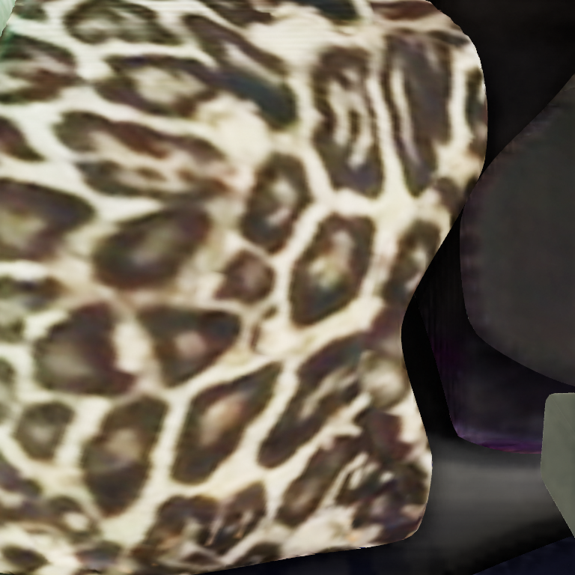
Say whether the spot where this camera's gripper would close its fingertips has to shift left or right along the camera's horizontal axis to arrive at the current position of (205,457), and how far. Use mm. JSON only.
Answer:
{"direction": "left", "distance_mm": 18}

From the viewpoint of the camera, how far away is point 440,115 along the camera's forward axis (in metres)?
0.13

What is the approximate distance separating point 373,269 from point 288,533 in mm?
80

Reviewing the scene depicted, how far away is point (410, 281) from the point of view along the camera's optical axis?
12.6 centimetres

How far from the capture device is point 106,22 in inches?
6.19

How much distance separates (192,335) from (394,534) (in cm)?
8.8

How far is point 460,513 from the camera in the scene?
16.0 cm

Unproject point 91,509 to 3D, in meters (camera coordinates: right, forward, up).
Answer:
(-0.054, 0.129, -0.061)

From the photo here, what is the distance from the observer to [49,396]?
125mm

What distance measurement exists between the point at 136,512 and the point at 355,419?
64 millimetres

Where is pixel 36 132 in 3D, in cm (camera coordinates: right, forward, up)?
(-7.2, 13.6, 4.5)

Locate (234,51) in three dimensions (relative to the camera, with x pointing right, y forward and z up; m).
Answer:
(-0.016, 0.140, 0.070)

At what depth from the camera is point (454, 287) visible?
0.14 metres

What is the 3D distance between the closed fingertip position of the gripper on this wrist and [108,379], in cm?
6.0

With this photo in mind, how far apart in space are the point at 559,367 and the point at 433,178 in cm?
5.7

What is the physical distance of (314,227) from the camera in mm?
121

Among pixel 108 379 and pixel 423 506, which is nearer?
pixel 108 379

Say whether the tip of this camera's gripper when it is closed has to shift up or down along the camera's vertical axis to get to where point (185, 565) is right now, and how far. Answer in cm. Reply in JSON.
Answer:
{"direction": "down", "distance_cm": 5.4}

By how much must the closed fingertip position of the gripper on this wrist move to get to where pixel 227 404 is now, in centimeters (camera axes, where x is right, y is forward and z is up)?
(-1.2, 4.3, -0.4)

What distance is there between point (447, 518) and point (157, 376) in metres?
0.11

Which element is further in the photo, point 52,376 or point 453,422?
point 453,422

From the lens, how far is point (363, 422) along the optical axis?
0.13 metres

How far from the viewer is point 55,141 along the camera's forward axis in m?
0.13
